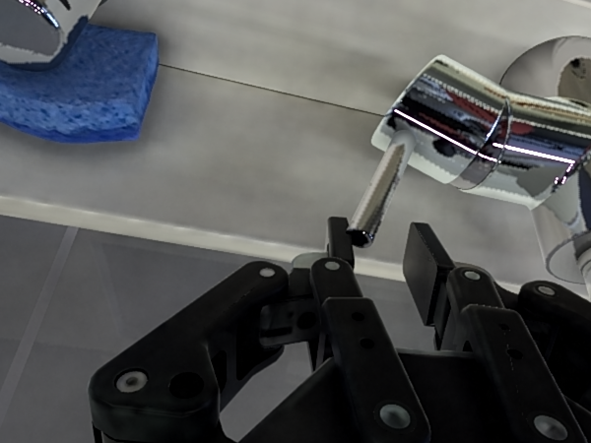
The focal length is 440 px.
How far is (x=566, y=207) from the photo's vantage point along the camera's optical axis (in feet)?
0.580

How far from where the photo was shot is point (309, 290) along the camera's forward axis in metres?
0.123

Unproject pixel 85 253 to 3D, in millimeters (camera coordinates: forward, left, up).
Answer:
(191, 90, -14)

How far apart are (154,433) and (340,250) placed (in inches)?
3.07

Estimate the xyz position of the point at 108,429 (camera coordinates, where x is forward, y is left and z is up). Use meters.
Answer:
(0.079, 0.033, -0.037)

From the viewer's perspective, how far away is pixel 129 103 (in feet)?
0.626

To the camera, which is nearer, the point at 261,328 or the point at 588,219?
the point at 261,328

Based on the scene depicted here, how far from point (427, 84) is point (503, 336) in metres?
0.113

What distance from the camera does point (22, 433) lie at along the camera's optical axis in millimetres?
152

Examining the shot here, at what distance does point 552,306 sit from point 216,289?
86 mm

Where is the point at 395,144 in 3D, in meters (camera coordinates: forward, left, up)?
(0.176, -0.040, 0.031)

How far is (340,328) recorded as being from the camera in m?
0.093

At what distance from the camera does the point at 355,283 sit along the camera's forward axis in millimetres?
117

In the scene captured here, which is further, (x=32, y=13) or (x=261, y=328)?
(x=32, y=13)

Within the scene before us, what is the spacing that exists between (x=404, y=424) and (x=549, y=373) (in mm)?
34

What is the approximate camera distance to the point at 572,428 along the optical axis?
0.072 meters

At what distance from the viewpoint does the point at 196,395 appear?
3.11 inches

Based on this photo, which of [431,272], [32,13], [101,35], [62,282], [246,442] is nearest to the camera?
[246,442]

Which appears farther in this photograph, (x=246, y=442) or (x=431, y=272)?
(x=431, y=272)

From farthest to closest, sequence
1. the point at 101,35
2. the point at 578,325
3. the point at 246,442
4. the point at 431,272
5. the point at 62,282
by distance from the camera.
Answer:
1. the point at 101,35
2. the point at 62,282
3. the point at 431,272
4. the point at 578,325
5. the point at 246,442

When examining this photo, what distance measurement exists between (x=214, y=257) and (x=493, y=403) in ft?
0.472

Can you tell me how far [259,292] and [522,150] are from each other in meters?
0.127

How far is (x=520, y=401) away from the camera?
0.077m
